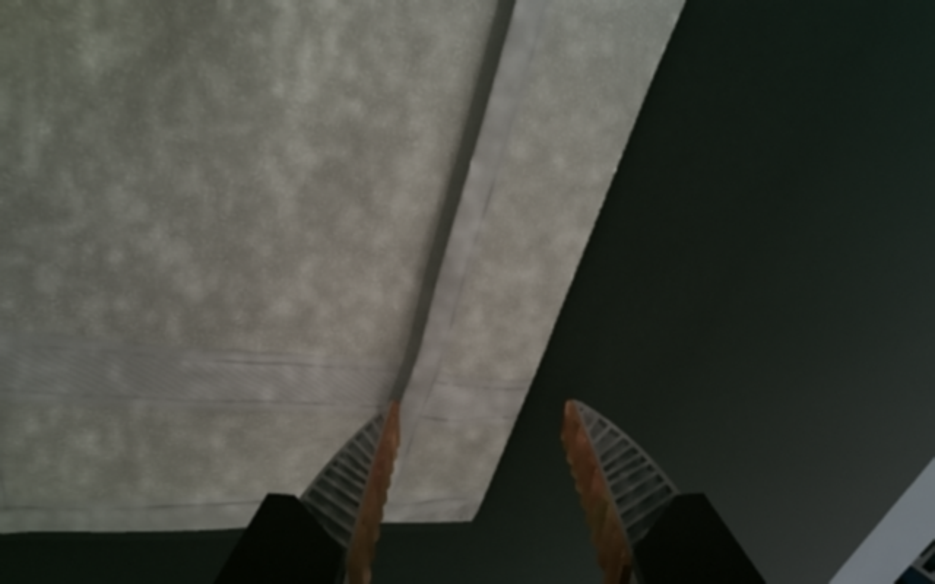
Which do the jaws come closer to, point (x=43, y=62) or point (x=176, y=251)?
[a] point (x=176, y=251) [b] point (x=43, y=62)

[a]

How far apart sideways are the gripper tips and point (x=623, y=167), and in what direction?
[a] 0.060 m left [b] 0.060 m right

[b]

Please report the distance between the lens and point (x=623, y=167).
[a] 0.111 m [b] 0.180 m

[b]

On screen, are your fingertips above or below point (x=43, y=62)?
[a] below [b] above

[a]

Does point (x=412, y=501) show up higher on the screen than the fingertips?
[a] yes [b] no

[b]

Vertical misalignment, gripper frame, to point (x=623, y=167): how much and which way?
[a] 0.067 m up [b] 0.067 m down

[a]

